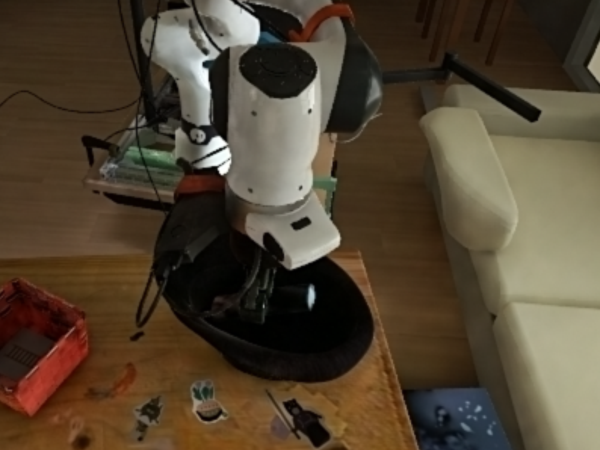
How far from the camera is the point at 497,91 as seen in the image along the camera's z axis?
1181mm

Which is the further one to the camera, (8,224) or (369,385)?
(8,224)

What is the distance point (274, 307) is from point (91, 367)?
0.267m

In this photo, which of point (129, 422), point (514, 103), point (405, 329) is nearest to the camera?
point (129, 422)

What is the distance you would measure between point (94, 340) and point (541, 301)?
1360 mm

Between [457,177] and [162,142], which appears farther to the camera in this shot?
[457,177]

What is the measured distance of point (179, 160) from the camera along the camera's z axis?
638mm

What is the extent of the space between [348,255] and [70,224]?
5.532ft

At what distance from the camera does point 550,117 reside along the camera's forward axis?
2.255m

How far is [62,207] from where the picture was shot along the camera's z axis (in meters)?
2.292

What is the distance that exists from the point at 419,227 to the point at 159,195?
1.376 meters

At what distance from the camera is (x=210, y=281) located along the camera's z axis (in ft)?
2.454

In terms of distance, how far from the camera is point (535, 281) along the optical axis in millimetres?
1688

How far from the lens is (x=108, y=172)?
1.322 meters

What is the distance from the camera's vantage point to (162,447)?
644mm

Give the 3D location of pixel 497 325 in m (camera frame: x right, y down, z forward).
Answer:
(0.565, 0.289, 1.637)

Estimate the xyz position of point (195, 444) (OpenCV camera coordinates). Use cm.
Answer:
(-12.7, 26.5, 65.2)
